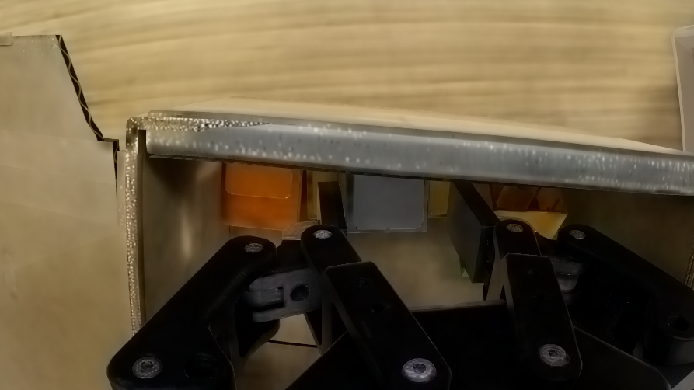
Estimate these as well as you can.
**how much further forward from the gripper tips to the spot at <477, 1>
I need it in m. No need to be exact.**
0.05 meters.

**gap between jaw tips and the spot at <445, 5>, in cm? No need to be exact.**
9 centimeters.

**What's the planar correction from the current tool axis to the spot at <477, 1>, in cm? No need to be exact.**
4 centimeters right and 7 centimeters up.

